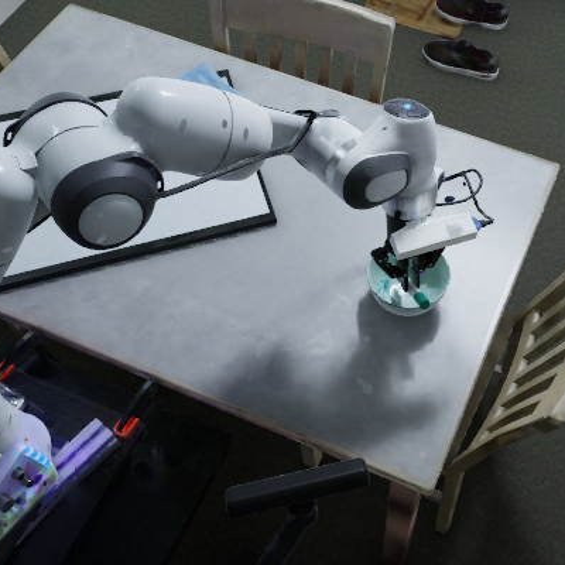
Input: Give your best guess for how wide the trainer at (462, 50) is.
Output: 0.4ft
Input: Sanity check: how long is the trainer at (462, 50) really?
Output: 0.9ft
Input: what depth is the trainer at (462, 50) at
Output: 9.1ft
